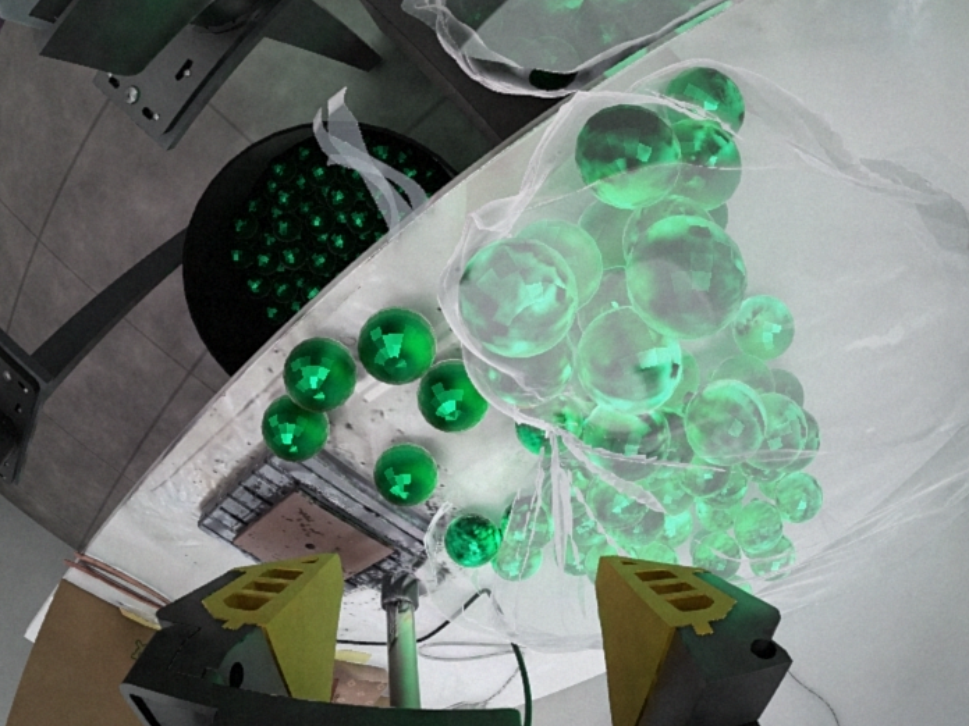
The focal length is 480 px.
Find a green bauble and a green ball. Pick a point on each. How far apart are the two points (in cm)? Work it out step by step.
Green bauble: pixel (479, 536), depth: about 39.8 cm
Green ball: pixel (306, 433), depth: about 31.3 cm
Difference across the image: about 15.6 cm
Depth difference = 39.8 - 31.3 = 8.5 cm
Total distance = sqrt(difference across the image^2 + depth difference^2) = sqrt(15.6^2 + 8.5^2) = 17.8 cm
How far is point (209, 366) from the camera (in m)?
1.150
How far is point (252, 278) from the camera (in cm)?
77.2
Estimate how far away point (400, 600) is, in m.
0.436
